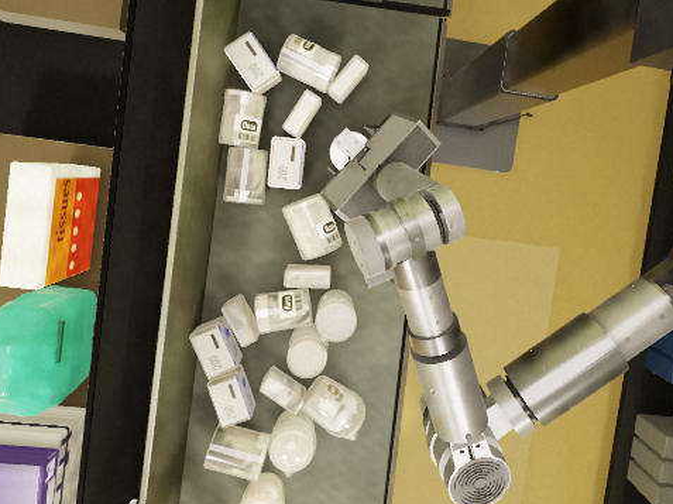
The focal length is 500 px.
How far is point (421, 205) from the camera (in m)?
0.456
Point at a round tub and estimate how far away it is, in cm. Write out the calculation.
Position in the image: (236, 446)
Opposite edges: (210, 443), (252, 455)
Size in pixels = √((252 - 210)² + (455 - 443)²) = 44 px
True size ≈ 6.7 cm
Depth = focal length × true size / size in pixels = 500 × 6.7 / 44 = 76.1 cm
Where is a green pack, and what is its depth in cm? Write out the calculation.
Position in the image: (30, 338)
Opposite edges: (33, 416), (47, 288)
Size in pixels = √((47 - 33)² + (416 - 288)²) = 129 px
True size ≈ 15.2 cm
Depth = focal length × true size / size in pixels = 500 × 15.2 / 129 = 58.9 cm
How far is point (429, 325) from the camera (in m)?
0.482
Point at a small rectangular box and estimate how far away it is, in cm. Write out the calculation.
Position in the image: (347, 75)
Opposite edges: (333, 97), (363, 60)
Size in pixels = √((363 - 333)² + (97 - 60)²) = 48 px
True size ≈ 7.5 cm
Depth = focal length × true size / size in pixels = 500 × 7.5 / 48 = 78.1 cm
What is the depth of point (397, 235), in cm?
44.6
